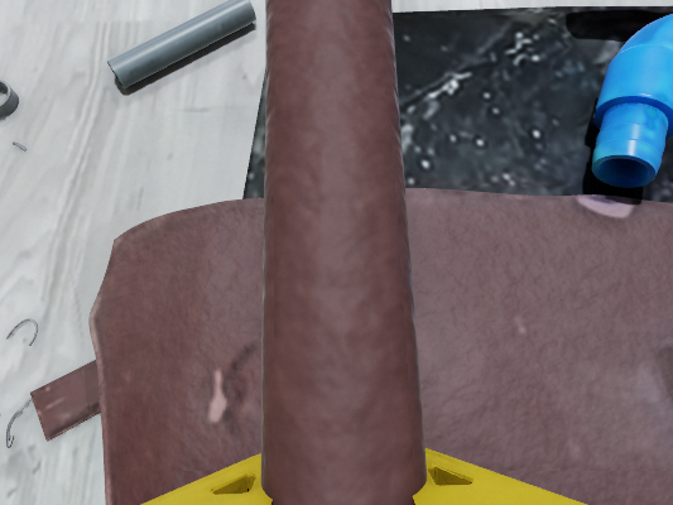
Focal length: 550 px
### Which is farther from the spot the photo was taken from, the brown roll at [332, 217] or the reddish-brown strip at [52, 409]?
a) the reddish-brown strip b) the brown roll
a

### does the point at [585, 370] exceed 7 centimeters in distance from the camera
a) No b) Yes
b

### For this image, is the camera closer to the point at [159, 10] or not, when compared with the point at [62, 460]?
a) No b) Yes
a

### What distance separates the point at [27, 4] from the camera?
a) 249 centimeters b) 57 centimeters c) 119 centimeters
b

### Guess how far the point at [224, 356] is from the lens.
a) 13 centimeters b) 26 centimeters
a

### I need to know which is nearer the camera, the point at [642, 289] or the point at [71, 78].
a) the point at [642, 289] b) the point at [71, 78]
a

